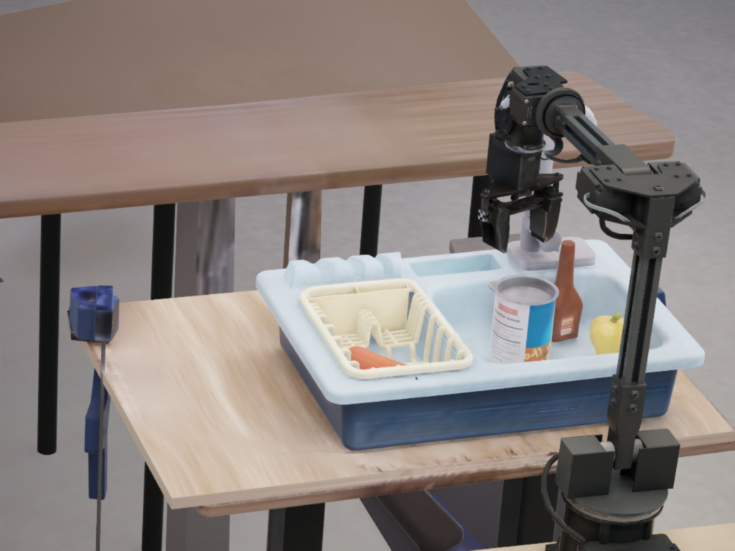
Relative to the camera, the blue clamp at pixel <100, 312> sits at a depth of 2.80 m.
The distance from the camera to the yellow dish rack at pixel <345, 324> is 2.83 m.
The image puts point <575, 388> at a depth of 2.76 m.
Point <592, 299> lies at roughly 2.94 m from the camera.
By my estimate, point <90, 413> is 2.87 m from the camera.
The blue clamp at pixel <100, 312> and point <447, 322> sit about 0.35 m from each other.
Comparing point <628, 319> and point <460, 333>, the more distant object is point <460, 333>.
